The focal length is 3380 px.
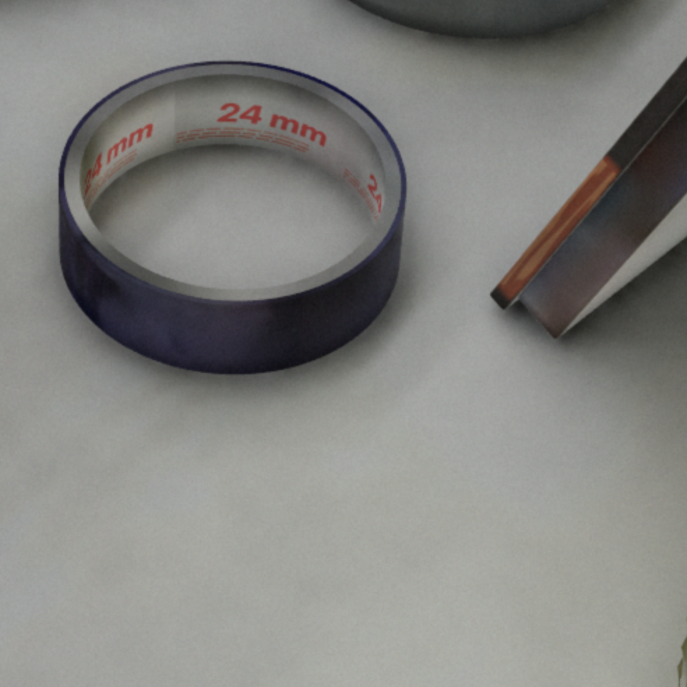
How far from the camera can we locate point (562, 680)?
774 millimetres

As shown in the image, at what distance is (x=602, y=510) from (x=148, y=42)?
0.643 ft

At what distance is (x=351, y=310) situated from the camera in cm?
83.3

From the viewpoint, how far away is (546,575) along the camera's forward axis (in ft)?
2.607

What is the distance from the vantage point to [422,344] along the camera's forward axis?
84.3 cm

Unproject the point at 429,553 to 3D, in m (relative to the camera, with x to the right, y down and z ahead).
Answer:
(0.020, 0.049, 0.797)

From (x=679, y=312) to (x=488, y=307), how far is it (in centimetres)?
4.9

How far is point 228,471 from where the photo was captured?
81.1 centimetres

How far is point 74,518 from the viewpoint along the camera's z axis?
0.799m

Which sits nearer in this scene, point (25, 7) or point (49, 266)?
point (49, 266)

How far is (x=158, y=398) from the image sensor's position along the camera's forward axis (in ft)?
2.709

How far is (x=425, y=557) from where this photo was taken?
2.613 feet

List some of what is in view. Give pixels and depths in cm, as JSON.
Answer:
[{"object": "small tape roll", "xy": [88, 166], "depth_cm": 85.6}]

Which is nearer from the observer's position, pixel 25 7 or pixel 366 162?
pixel 366 162

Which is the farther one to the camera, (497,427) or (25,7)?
(25,7)

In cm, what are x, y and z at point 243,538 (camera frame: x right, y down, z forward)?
(-2.4, 4.6, 79.7)

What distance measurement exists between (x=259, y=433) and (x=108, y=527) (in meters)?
0.047

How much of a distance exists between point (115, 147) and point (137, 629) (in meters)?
0.147
